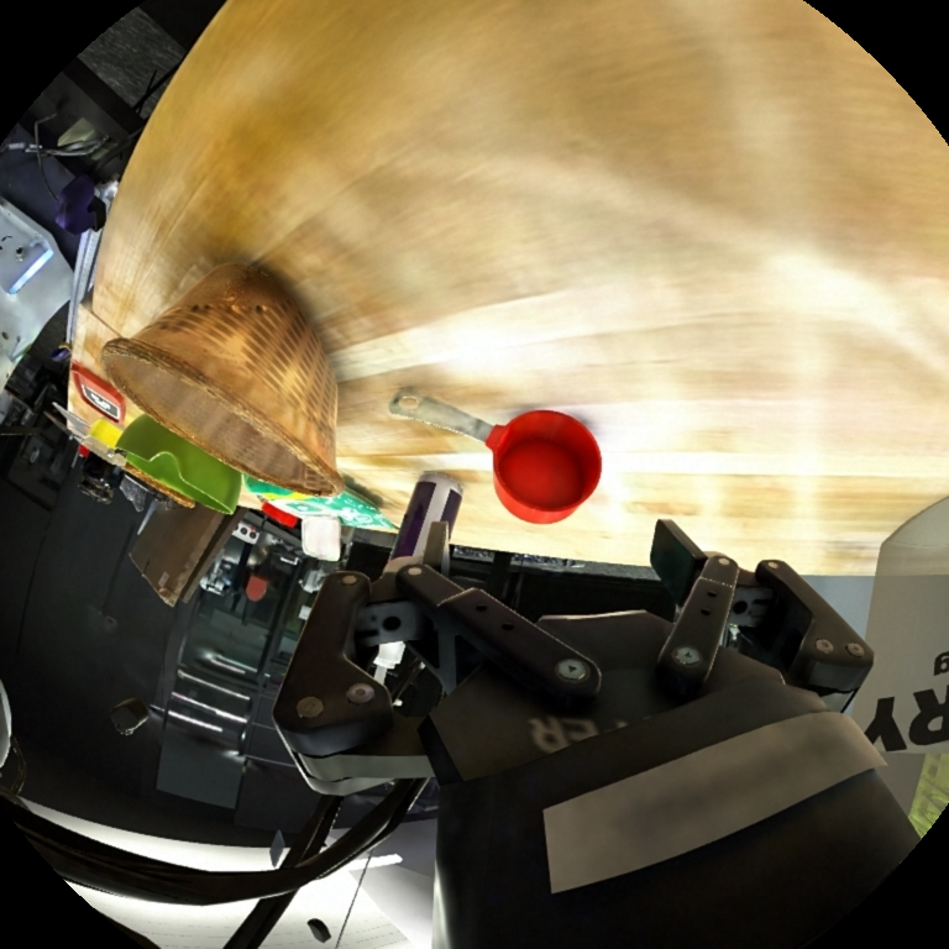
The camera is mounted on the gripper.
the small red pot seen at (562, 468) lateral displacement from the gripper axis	Right 2.2 cm
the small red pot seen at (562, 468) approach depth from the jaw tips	8.3 cm
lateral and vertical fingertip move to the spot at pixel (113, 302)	Left 35.0 cm and up 15.1 cm
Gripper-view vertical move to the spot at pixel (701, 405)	Up
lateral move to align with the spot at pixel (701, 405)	Right 8.5 cm
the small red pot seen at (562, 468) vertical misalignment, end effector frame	Up 0.3 cm
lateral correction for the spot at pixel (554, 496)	Right
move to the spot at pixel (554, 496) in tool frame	Right 1.5 cm, down 1.1 cm and forward 7.2 cm
